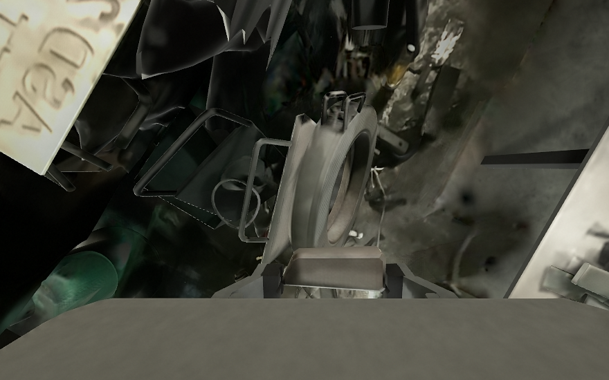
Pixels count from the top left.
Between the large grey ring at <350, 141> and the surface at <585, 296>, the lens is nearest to the surface at <585, 296>.
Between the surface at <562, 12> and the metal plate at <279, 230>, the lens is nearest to the metal plate at <279, 230>.
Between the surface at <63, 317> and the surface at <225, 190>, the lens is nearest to the surface at <63, 317>.
